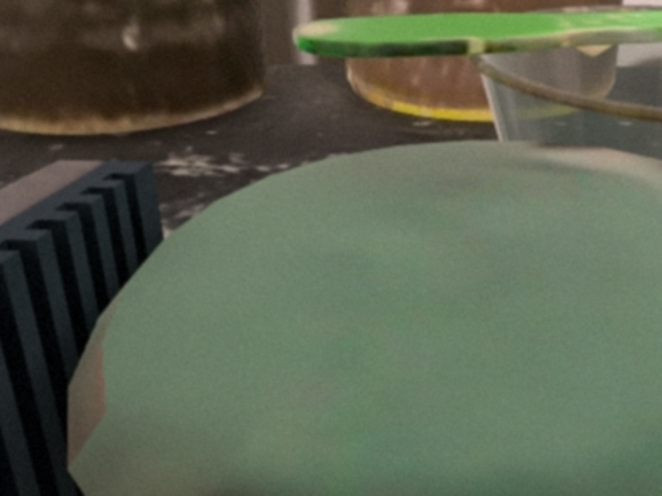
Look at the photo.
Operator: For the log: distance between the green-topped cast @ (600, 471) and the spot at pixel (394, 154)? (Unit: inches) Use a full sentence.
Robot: The spot at pixel (394, 154) lies at a distance from the green-topped cast @ (600, 471) of about 2.1in.
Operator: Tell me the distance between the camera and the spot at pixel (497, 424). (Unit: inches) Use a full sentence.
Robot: The spot at pixel (497, 424) has a depth from the camera of 1.8in.
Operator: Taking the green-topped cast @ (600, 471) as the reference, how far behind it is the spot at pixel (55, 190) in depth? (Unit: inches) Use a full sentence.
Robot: Compared with the green-topped cast @ (600, 471), the spot at pixel (55, 190) is farther from the lens by 1.1in.
